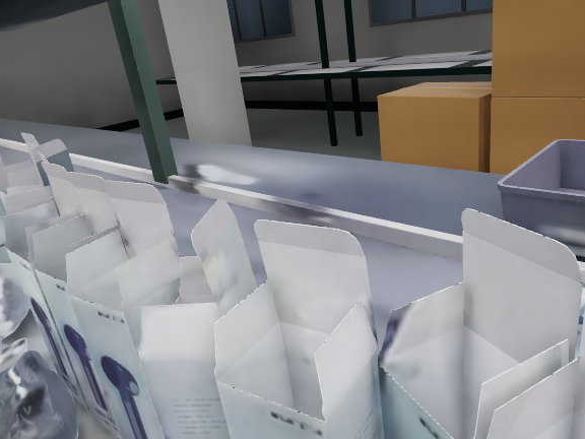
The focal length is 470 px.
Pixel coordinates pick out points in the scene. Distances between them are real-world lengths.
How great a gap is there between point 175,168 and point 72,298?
0.985m

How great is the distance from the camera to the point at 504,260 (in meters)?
0.221

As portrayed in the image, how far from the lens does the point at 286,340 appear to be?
301 millimetres

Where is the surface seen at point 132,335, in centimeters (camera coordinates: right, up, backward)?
(-11.6, -8.4, -34.5)

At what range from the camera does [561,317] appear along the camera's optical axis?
0.652ft

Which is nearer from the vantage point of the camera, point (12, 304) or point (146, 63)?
point (12, 304)

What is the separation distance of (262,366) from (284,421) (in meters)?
0.057

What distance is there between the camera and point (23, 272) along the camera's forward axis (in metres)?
0.478

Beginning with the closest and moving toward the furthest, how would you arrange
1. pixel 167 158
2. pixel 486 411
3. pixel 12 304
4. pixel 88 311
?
pixel 486 411 < pixel 88 311 < pixel 12 304 < pixel 167 158

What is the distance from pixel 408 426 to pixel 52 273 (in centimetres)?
35.5

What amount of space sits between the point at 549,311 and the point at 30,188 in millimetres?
597

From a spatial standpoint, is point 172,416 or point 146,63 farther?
point 146,63

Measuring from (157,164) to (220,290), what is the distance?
1105 mm

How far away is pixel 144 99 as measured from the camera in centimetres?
123.0

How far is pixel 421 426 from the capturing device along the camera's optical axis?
219mm

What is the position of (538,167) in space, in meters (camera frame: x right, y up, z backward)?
(0.433, 0.092, -0.800)

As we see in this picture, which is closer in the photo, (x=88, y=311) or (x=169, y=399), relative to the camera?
(x=169, y=399)

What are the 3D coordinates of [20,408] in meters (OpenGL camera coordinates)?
(-0.246, -0.171, -0.436)

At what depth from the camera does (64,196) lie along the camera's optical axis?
49.5 centimetres

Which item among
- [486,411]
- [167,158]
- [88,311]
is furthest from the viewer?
[167,158]

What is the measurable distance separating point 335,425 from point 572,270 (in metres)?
0.128

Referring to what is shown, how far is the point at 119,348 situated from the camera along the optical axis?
1.187 ft

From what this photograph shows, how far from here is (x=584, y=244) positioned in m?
0.640
